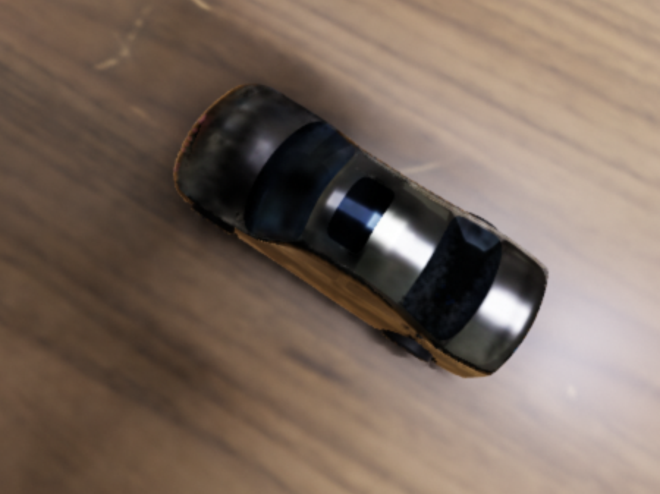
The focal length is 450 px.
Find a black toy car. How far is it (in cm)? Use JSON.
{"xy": [333, 183], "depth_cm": 7.8}
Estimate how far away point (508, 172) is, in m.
0.101
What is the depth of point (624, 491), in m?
0.089
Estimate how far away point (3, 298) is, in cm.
9.5
